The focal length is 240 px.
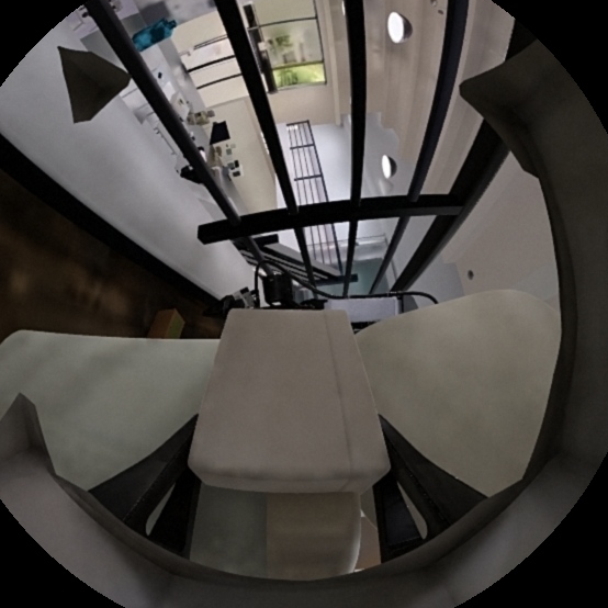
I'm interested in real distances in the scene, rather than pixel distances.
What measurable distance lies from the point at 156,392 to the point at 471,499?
6.09 inches

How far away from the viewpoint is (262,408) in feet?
0.275

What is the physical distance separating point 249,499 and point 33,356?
243 mm

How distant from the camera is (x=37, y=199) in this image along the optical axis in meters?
0.224

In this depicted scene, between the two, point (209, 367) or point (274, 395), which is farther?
point (209, 367)

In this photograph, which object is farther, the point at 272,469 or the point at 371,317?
the point at 371,317

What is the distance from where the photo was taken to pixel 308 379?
0.097 meters

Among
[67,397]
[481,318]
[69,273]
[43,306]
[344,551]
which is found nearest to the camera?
[344,551]

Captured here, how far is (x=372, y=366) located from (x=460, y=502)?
0.433 ft

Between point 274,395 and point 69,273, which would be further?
point 69,273

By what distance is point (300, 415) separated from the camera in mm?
83

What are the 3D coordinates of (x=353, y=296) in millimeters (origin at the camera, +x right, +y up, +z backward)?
(117, 16, -568)

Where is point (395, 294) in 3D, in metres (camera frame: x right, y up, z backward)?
(0.220, 0.021, -0.559)

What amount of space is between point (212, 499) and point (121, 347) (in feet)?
0.465

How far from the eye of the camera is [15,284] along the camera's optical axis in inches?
7.69

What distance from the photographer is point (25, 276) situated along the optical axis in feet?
0.711

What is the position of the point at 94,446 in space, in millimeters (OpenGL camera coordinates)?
(-112, -81, -83)

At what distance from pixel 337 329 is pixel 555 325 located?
0.213m

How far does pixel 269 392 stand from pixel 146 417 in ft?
0.260

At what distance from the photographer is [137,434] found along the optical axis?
0.313 feet

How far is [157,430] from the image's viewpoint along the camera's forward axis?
0.100m

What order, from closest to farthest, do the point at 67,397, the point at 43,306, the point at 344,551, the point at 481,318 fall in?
the point at 344,551, the point at 67,397, the point at 481,318, the point at 43,306

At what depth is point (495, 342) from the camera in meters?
0.150
